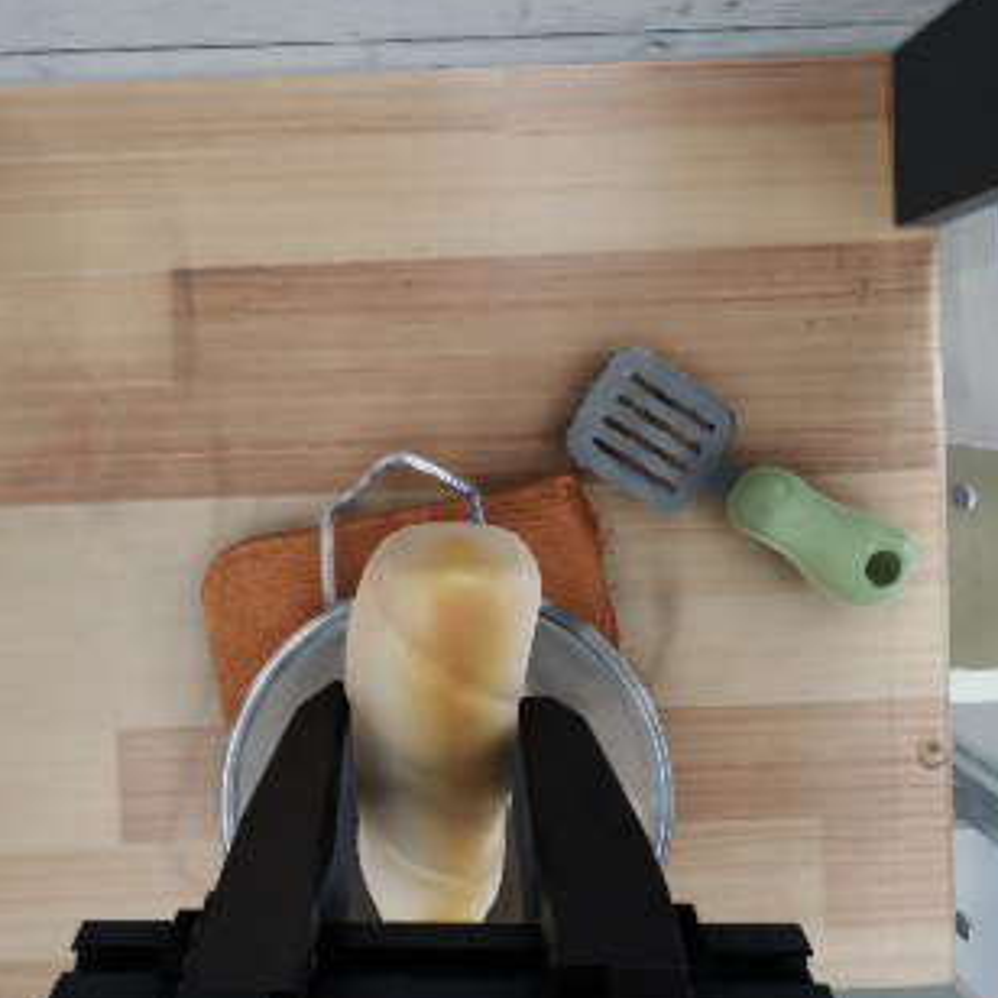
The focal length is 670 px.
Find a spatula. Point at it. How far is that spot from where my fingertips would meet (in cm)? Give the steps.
Where the fingertips would meet: at (436, 729), depth ≈ 12.7 cm
Spatula: at (840, 565), depth ≈ 15.6 cm
Forward = object depth − fingertip depth = 15.6 − 12.7 = 2.9 cm
Right of the fingertips ≈ 9.4 cm
Down from the fingertips ≈ -2.5 cm
Total distance = √(forward² + right² + down²) = √(2.9² + 9.4² + (-2.5)²) = 10.1 cm
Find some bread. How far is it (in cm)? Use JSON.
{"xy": [445, 779], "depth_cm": 11.3}
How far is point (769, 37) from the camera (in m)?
0.162
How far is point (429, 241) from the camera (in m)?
0.173
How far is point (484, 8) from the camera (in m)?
0.146
